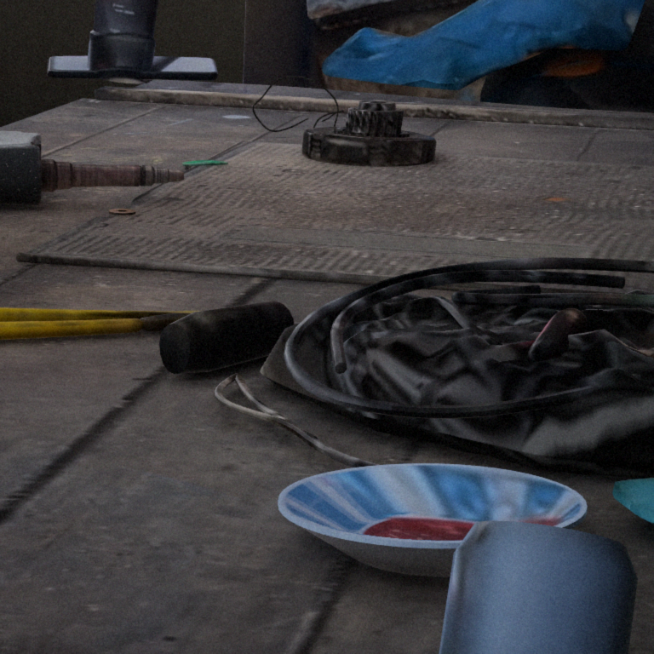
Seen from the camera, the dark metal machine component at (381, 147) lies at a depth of 1.8 meters.
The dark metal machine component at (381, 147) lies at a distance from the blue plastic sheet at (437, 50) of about 0.6 meters.
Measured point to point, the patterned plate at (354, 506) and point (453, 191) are 0.8 meters apart.
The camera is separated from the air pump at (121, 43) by 2.2 meters.
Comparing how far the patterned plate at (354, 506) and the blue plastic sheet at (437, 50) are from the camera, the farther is the blue plastic sheet.
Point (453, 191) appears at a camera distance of 1.6 meters.
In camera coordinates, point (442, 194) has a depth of 1.6 meters.
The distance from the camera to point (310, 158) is 1.8 meters.
